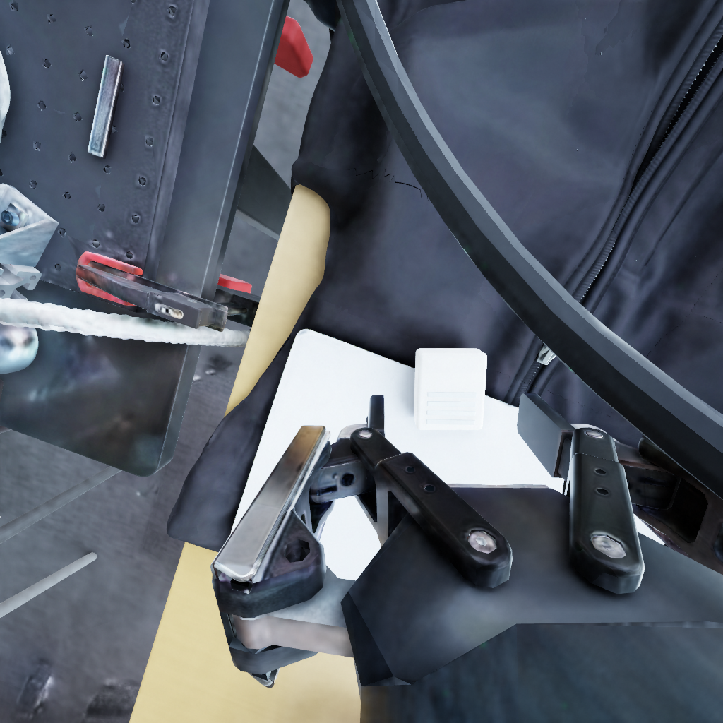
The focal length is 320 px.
### Give the horizontal offset in the image from the fingertips to the flat bar at <110, 71>. In cm, please.
Best guess: 21.0 centimetres to the left.

### Give the horizontal offset in the image from the fingertips to the surface at <162, 302>. In cm, please.
Best guess: 17.0 centimetres to the left.

### Give the horizontal offset in the image from the fingertips to the surface at <21, 348>. In cm, please.
Best guess: 31.0 centimetres to the left.

### Give the horizontal offset in the image from the fingertips to the surface at <702, 315>. In cm, please.
Best guess: 15.7 centimetres to the right.

### What's the depth to the surface at <21, 348> in cm?
24.4 centimetres or so.

### To have my jaws aim straight at the flat bar at <110, 71>, which way in my camera view: up or down?
Up.

### fingertips to the flat bar at <110, 71>, forward component along the gripper's axis only in cm?
Approximately 8.2 centimetres.

